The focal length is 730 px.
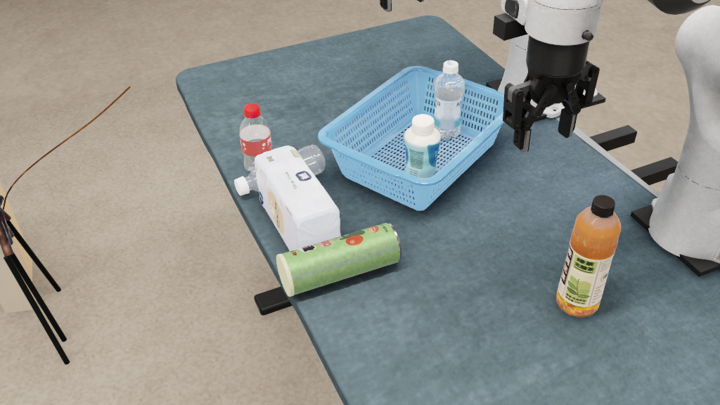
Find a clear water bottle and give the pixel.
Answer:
(444, 107)

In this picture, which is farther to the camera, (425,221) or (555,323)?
(425,221)

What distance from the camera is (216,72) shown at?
1753 millimetres

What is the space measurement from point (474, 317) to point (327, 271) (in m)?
0.243

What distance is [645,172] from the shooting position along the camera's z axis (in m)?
1.458

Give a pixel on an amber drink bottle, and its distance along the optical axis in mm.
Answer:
[578,278], 1092 mm

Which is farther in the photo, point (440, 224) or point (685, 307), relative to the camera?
point (440, 224)

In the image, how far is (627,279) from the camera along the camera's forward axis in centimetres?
120.6

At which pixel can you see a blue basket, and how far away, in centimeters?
(415, 75), 155.2 centimeters

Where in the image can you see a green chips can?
[350,248]

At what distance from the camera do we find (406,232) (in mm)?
1303

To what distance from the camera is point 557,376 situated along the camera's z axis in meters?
1.060

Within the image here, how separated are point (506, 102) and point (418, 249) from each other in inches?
15.47

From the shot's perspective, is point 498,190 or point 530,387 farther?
point 498,190

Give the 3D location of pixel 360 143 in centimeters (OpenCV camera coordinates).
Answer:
(0.1, -11.7, 145.9)

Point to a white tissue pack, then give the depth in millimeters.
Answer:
[304,206], 1191 millimeters

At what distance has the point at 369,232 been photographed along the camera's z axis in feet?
3.940

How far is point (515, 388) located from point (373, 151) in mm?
608

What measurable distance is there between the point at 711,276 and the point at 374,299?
561 mm

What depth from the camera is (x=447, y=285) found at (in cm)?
120.2

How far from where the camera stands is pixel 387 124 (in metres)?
1.516

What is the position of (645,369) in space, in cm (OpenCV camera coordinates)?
(41.8, 24.4, 106.7)
